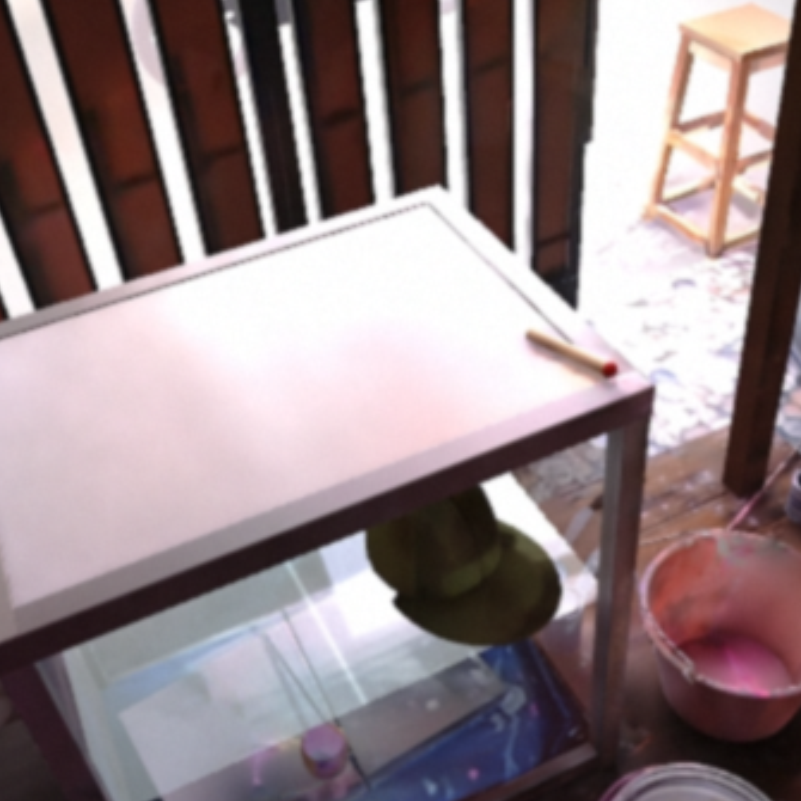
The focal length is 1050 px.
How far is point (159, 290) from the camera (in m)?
1.06
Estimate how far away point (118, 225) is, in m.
1.83
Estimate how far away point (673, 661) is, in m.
1.19
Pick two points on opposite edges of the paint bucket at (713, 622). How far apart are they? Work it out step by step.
Real size: about 24.5 cm
Opposite edges: (723, 530), (778, 731)
Size in the image = sqrt((778 - 723)^2 + (731 - 530)^2) = 208 px
